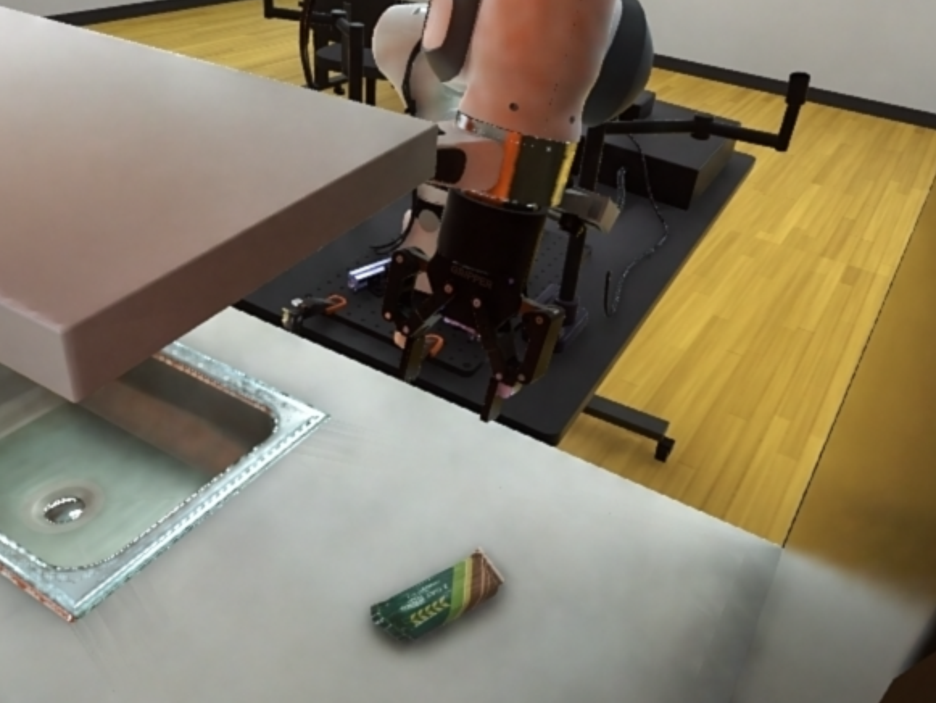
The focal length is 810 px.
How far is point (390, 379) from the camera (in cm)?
106.6
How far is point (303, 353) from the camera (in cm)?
110.0
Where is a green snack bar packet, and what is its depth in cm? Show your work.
Location: (442, 587)
Edges: (382, 628), (497, 567)
Size in pixels = √((497 − 382)² + (628 − 567)²) = 130 px
Physical size ≈ 12.9 cm
Distance from the camera = focal length × physical size / size in pixels = 810 × 12.9 / 130 = 80.4 cm
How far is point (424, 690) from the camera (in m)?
0.69
